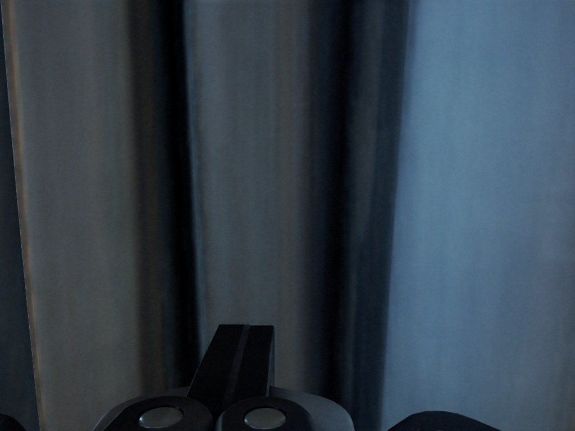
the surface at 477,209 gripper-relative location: right: 3.3 inches, up: 1.1 inches, forward: 3.3 inches
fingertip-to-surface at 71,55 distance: 4.3 inches
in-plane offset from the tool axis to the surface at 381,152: right: 2.3 inches, up: 2.2 inches
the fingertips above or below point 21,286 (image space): below
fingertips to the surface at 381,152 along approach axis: 5.9 inches
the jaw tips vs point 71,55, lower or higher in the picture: lower
